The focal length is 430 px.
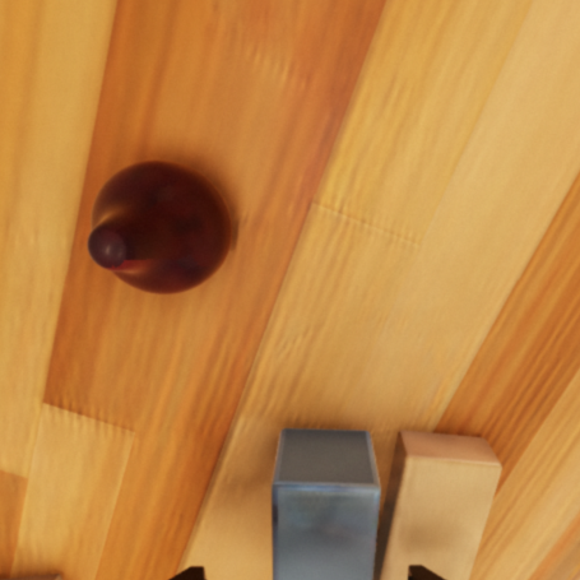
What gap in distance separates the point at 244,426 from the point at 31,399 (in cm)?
6.9

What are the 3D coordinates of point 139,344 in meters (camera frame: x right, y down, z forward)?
(-0.046, 0.017, 0.133)

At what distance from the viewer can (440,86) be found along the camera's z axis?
4.32 inches

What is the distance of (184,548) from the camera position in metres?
0.153

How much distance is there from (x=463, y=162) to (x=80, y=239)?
0.348 ft

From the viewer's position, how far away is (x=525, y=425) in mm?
131

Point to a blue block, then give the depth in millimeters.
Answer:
(335,541), 112 millimeters

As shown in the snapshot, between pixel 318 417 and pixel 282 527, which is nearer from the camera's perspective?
pixel 282 527

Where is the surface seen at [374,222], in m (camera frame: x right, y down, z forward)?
(0.023, -0.018, 0.119)

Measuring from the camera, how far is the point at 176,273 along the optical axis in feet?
0.328

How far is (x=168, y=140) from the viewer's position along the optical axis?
118 mm

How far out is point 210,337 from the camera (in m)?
0.131

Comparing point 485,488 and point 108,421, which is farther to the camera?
point 108,421

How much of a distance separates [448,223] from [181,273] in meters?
0.071

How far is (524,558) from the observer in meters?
0.144

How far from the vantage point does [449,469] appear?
118mm

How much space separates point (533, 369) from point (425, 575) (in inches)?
2.66
